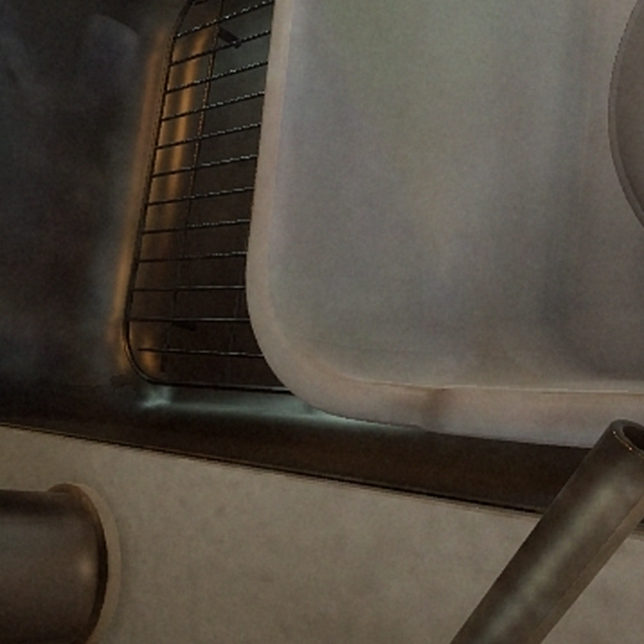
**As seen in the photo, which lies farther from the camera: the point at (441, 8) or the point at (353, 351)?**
point at (441, 8)

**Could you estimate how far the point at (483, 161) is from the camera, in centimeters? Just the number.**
35.4

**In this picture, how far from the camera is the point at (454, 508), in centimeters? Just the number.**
16.0

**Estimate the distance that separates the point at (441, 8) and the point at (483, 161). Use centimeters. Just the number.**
6.5

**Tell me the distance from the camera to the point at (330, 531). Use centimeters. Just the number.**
17.7

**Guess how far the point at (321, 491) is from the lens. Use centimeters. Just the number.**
18.1

